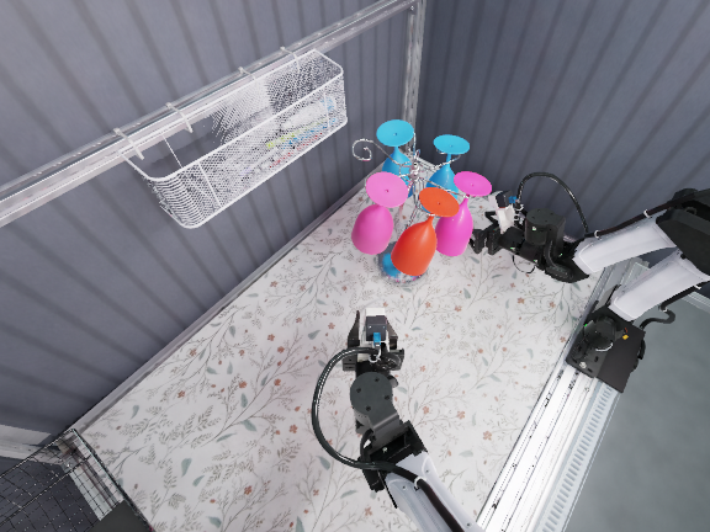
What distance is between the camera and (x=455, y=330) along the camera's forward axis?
846mm

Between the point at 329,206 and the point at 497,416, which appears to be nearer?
the point at 497,416

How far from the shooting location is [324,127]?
721 mm

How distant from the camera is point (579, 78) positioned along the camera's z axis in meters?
0.753

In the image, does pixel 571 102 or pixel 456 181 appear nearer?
pixel 456 181

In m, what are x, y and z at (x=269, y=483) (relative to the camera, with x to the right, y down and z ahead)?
(-0.158, 0.413, 0.700)

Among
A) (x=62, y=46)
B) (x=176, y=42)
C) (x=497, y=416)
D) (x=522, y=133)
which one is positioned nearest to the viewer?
(x=62, y=46)

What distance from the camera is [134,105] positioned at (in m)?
0.562

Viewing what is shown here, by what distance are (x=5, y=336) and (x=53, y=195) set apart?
262mm

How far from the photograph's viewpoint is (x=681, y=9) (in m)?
0.580

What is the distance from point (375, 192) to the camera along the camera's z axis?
61.7 cm

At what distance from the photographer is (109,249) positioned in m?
0.659

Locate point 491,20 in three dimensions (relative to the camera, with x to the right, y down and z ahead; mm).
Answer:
(319, -569, 808)

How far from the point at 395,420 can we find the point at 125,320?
60.5cm

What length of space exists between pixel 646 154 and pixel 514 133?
12.27 inches

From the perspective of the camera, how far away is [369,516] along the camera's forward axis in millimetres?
658

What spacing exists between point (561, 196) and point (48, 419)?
1302mm
